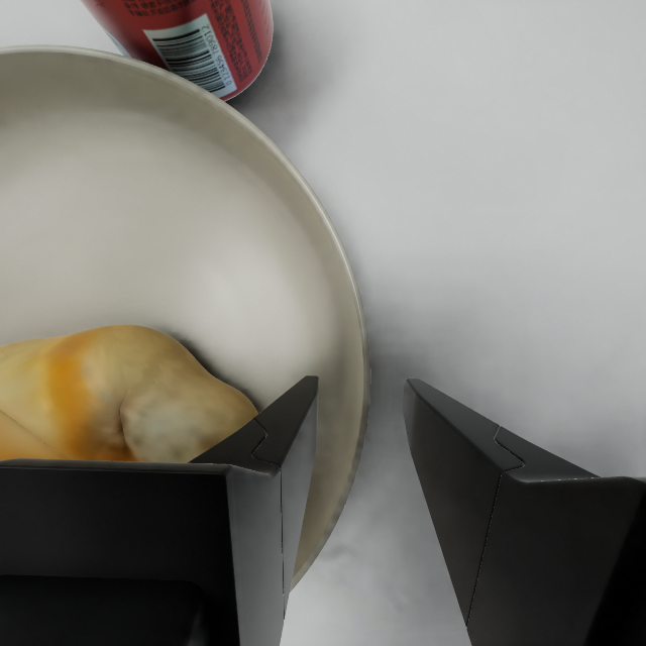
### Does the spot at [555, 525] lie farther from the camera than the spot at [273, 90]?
no

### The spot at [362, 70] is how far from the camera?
0.144 m

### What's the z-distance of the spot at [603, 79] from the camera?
0.142 m

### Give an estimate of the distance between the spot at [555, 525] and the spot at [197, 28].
0.142 m

